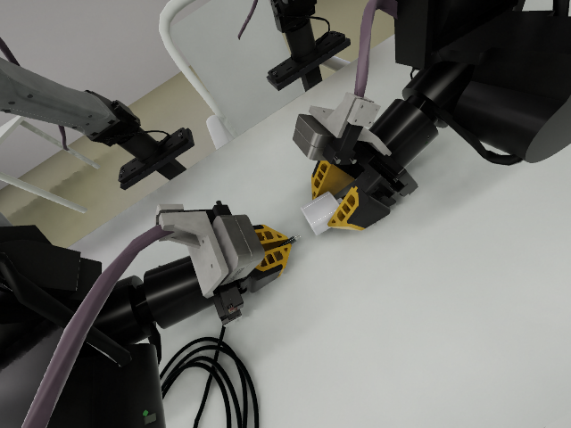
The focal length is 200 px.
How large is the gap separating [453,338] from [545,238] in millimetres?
128

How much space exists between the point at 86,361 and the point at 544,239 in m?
0.37

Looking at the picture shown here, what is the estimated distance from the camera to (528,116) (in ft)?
0.35

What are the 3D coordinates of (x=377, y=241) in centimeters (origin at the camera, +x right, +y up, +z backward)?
(11.1, -3.2, -22.4)

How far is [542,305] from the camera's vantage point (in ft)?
0.47

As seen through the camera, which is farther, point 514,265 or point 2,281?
point 514,265

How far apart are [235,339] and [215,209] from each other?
0.549 ft

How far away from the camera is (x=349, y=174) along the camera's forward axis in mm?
249

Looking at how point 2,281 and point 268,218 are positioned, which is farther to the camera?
point 268,218

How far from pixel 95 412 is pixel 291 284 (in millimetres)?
168

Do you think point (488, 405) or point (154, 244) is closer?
point (488, 405)

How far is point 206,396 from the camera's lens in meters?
0.22

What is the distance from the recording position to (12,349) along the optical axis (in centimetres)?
14.7

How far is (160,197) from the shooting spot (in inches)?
18.02

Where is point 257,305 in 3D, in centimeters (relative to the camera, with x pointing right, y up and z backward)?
(-3.1, -11.2, -24.6)

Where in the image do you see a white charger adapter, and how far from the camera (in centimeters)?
[319,213], 23.4 centimeters

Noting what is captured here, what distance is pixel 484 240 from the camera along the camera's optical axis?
18.1 cm

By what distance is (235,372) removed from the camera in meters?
0.22
